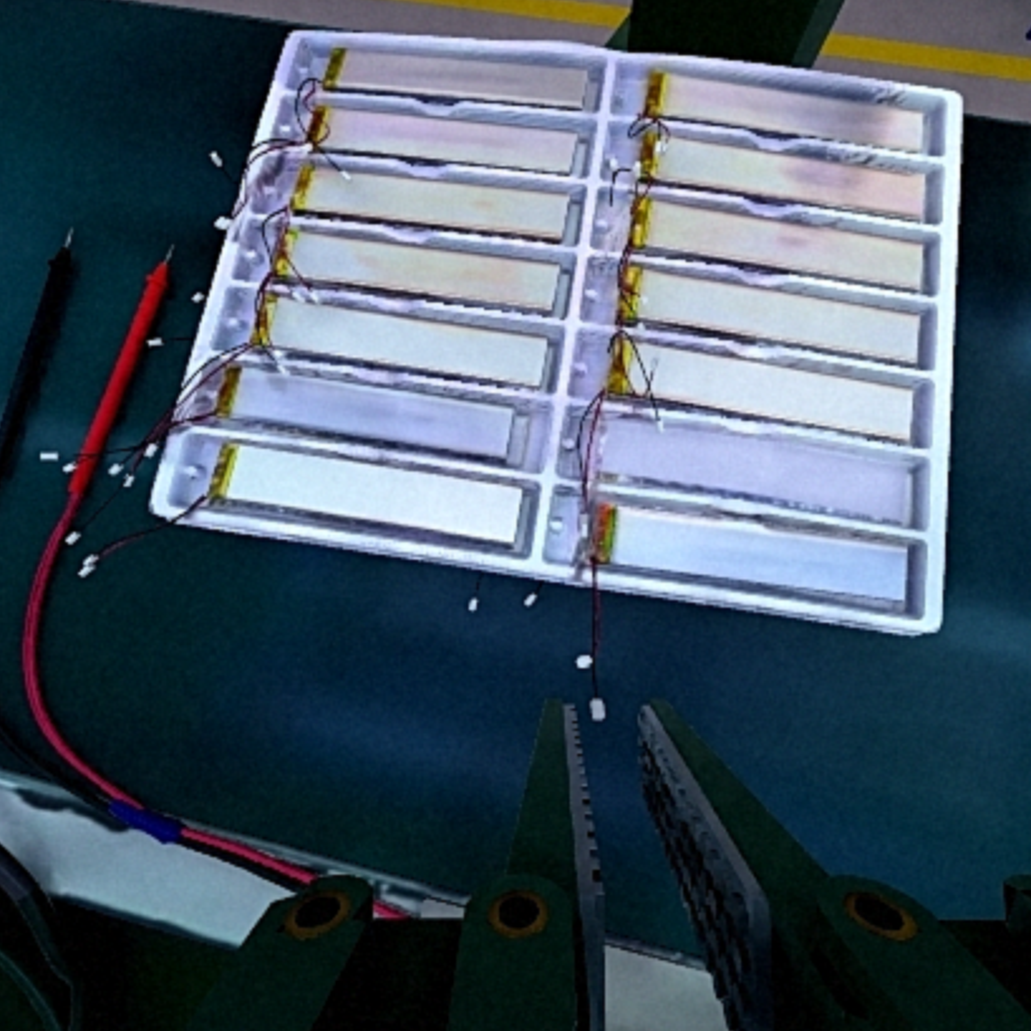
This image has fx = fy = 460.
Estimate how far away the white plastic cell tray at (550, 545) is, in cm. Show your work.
Physical span ~ 32.2 cm
Opposite edges: (219, 256), (952, 366)
Span in pixels = sqrt((952 - 219)**2 + (366 - 256)**2) = 741 px
Distance = focal length * physical span / span in pixels = 460 * 32.2 / 741 = 20.0 cm
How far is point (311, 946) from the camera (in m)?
0.042
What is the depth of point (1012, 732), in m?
0.186
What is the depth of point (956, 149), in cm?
20.6
